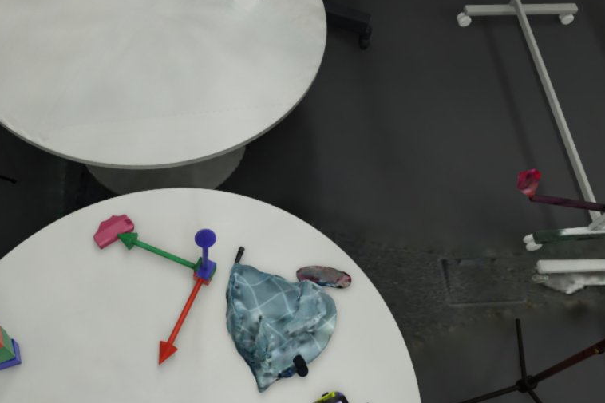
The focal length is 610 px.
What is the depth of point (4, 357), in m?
1.365
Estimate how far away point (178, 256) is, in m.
1.618
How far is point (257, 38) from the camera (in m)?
2.036
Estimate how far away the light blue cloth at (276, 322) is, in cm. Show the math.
Actual size ≈ 28.8 cm
Edges: (259, 392), (287, 281)
Apparent size = √((287 - 259)² + (392 - 281)²) = 114 px
Distance = focal length × actual size / apparent size = 610 × 28.8 / 114 = 154.1 cm
